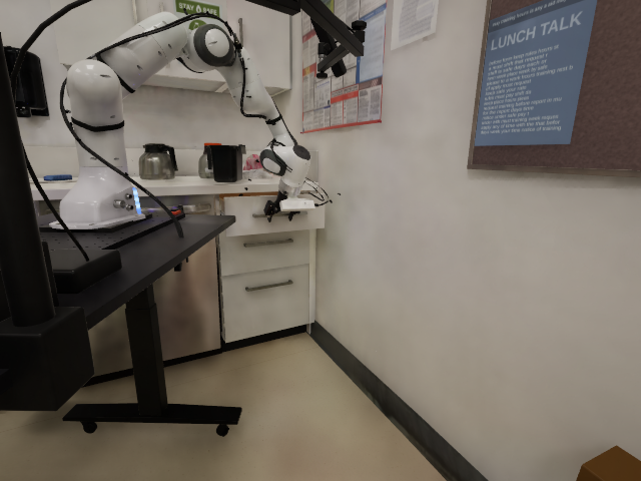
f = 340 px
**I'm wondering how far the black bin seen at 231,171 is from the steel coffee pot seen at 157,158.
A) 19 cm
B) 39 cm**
B)

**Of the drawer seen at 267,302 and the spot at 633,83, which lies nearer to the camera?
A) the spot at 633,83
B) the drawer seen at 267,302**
A)

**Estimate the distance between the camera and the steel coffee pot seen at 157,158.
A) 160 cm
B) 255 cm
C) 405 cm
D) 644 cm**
A)

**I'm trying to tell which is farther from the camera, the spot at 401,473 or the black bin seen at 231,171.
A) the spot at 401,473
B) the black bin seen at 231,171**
B)

